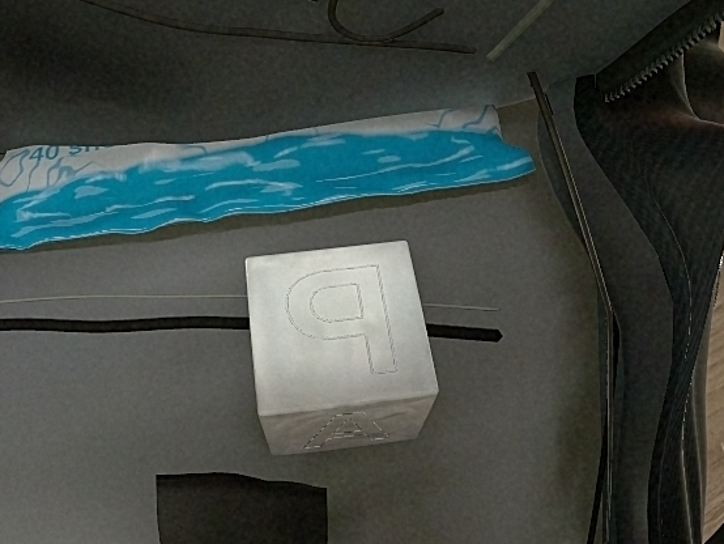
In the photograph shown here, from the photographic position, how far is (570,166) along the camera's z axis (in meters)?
0.217

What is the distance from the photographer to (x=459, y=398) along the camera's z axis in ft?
0.791

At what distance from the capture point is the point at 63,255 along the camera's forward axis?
0.247 m

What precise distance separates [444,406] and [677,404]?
85 millimetres

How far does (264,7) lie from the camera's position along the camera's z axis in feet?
0.585

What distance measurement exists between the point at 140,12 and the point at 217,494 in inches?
6.19

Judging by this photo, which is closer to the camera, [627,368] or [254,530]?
[627,368]

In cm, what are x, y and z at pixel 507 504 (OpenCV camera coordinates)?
(5.3, 8.4, 22.9)

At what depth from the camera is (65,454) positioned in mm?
211

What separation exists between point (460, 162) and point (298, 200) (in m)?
0.065

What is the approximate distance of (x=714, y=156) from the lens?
19.8cm

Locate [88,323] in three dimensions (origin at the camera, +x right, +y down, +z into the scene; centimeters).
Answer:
(-10.0, 2.0, 23.2)

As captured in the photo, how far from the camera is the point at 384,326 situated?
20.0cm

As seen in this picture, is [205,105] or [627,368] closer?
[627,368]

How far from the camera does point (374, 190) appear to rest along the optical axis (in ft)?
0.824

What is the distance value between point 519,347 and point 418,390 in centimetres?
7.1

